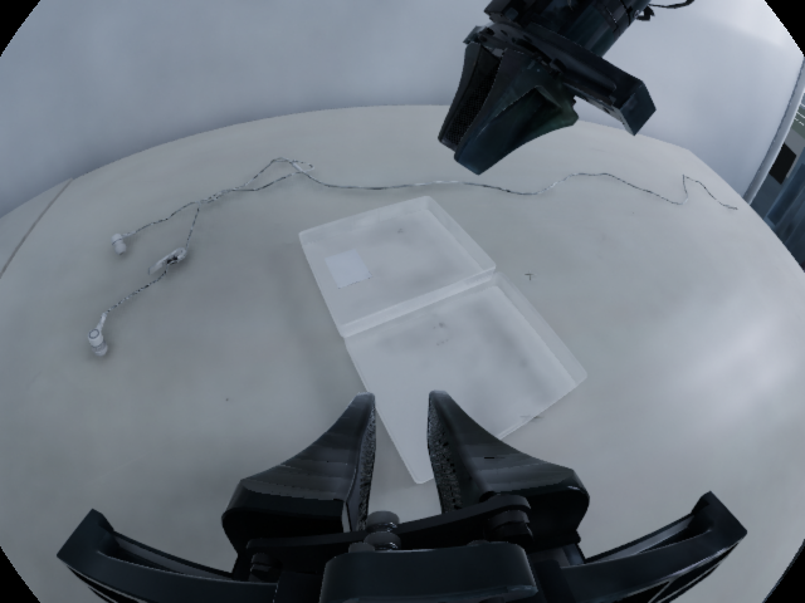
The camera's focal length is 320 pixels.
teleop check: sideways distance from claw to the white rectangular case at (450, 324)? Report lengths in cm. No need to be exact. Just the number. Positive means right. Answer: +3
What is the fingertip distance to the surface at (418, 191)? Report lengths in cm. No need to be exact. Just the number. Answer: 22
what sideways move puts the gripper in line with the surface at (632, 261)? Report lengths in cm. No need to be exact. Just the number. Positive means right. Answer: +21
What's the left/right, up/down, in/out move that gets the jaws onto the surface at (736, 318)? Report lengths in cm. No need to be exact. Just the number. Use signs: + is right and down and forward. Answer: [+34, +0, +8]
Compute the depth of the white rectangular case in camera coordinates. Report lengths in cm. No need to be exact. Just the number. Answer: 19
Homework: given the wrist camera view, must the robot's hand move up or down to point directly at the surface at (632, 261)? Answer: up
